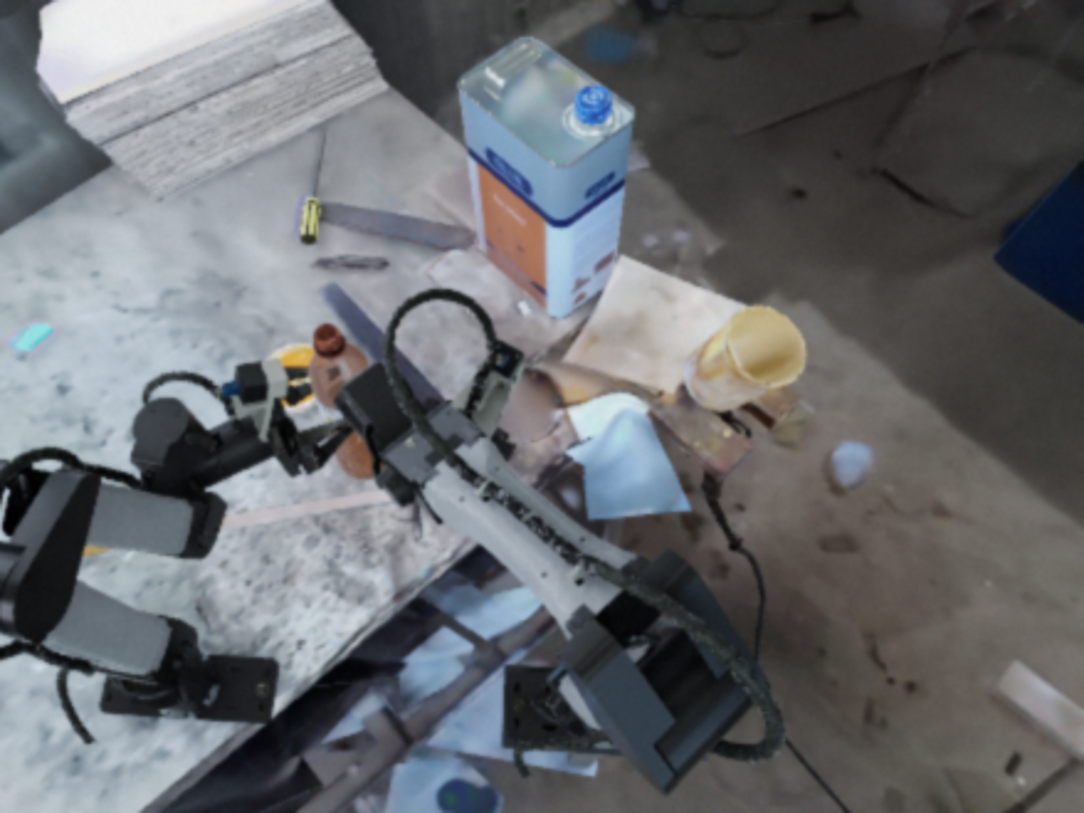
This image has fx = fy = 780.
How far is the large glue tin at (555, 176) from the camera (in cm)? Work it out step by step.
Real size ~ 33.2 cm
Edges: (537, 39), (574, 310)
Size in the image = sqrt((574 - 537)**2 + (310 - 39)**2) = 274 px
Depth = focal length * real size / size in the image = 780 * 33.2 / 274 = 94.5 cm
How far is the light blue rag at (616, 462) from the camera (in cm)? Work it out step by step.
Real size ~ 10.7 cm
Edges: (585, 472), (661, 448)
Size in the image = sqrt((661 - 585)**2 + (472 - 448)**2) = 80 px
Depth = focal length * real size / size in the image = 780 * 10.7 / 80 = 104.3 cm
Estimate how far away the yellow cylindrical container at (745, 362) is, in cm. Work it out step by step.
Real size ~ 8.8 cm
Edges: (714, 336), (776, 387)
Size in the image = sqrt((776 - 714)**2 + (387 - 336)**2) = 80 px
Depth = focal length * real size / size in the image = 780 * 8.8 / 80 = 85.8 cm
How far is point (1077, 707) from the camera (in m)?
1.671
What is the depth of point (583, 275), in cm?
99.6
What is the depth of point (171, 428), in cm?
75.6
